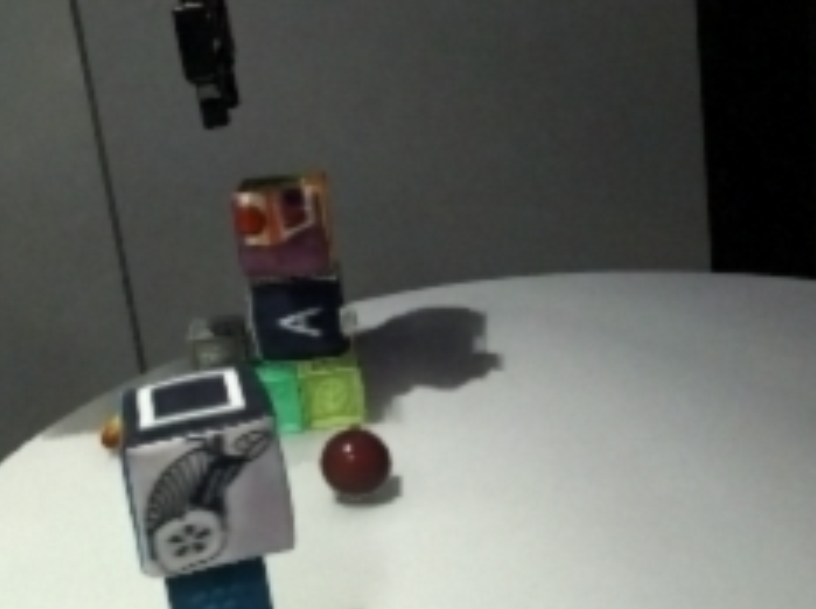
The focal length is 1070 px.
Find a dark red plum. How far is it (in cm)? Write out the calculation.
Position in the image: (344, 470)
Edge pixels: (319, 462), (391, 462)
Size in the image = 391 - 319 = 72 px
Actual size: about 5.4 cm
Distance = focal length * actual size / size in the image = 1070 * 5.4 / 72 = 80.2 cm
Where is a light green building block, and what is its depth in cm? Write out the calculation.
Position in the image: (337, 407)
Edge pixels: (326, 361), (337, 426)
Size in the image = sqrt((337 - 326)^2 + (426 - 361)^2) = 66 px
Actual size: about 5.8 cm
Distance = focal length * actual size / size in the image = 1070 * 5.8 / 66 = 94.0 cm
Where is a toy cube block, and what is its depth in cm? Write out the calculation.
Position in the image: (295, 232)
Edge pixels: (277, 175), (289, 276)
Size in the image = sqrt((289 - 277)^2 + (276 - 175)^2) = 102 px
Actual size: about 9.0 cm
Distance = focal length * actual size / size in the image = 1070 * 9.0 / 102 = 94.4 cm
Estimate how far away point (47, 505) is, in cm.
87.9
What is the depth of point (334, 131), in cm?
175.4
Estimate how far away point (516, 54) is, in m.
1.718
